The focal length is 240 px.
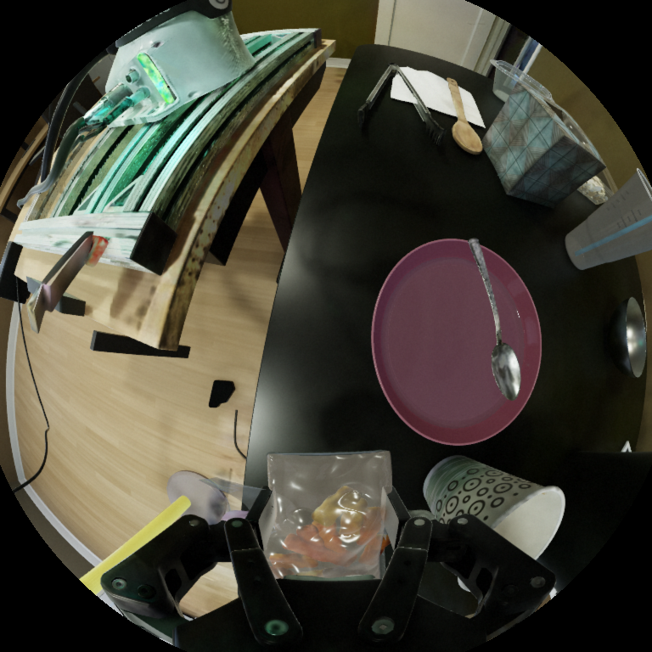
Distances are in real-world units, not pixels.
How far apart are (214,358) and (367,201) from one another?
2.965 ft

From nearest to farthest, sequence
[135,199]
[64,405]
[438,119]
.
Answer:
[135,199], [438,119], [64,405]

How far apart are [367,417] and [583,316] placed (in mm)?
345

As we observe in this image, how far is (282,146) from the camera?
11.11 inches

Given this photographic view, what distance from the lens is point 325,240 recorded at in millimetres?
221

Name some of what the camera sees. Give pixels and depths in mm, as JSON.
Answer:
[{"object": "brown wooden spoon", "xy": [472, 140], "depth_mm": 239}, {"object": "silver spoon", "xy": [506, 371], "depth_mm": 194}, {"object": "tissue box", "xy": [538, 170], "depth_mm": 170}, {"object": "tall plastic cup", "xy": [589, 244], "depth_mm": 172}]

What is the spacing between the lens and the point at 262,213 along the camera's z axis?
102.7 cm

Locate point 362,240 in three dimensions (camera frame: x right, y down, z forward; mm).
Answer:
(35, -81, 221)

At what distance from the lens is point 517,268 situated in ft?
0.712

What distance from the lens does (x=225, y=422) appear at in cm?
89.1

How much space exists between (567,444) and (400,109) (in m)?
0.537

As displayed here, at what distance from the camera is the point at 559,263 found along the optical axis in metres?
0.219

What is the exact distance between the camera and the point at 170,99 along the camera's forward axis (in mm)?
134

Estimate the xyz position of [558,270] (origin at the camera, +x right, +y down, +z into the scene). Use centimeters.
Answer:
(31.4, -7.5, 21.8)

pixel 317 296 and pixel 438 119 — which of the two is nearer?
pixel 317 296

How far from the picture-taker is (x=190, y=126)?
0.147 meters

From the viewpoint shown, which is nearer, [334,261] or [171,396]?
[334,261]

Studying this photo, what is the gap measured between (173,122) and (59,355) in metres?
1.855
